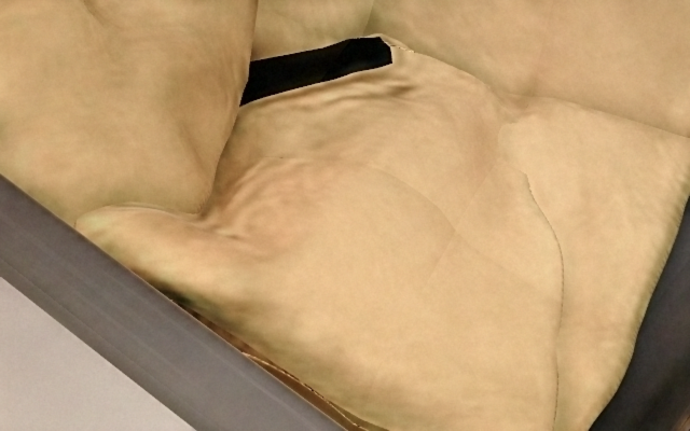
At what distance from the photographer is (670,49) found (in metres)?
0.285

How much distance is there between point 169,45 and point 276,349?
6.9 centimetres

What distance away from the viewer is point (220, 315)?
9.11 inches

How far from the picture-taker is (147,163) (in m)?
0.253

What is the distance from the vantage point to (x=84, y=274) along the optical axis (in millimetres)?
210

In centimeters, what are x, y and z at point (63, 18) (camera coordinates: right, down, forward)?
(-5.8, -4.0, 26.4)

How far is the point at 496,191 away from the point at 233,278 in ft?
0.249

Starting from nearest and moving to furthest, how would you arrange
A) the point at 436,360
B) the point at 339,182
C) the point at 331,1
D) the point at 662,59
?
the point at 436,360
the point at 339,182
the point at 662,59
the point at 331,1

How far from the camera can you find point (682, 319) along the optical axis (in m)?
0.275

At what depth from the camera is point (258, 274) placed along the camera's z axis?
0.230 meters

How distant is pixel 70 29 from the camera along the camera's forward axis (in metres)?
0.263

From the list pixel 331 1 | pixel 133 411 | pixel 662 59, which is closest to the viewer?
pixel 133 411

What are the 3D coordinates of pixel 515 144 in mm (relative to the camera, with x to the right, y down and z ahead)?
(38, -16, 290)

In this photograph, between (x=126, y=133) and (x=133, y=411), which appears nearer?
(x=133, y=411)

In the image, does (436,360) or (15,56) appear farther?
(15,56)

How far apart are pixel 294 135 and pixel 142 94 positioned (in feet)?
0.121

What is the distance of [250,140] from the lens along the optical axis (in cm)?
27.9

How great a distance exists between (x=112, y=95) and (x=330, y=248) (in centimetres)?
5.4

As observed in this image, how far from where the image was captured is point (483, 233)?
269 millimetres

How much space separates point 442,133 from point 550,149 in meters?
0.028

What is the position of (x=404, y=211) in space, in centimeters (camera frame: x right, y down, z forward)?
(1.2, -0.1, 25.7)

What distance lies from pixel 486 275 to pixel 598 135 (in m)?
0.051

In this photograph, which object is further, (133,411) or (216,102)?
(216,102)
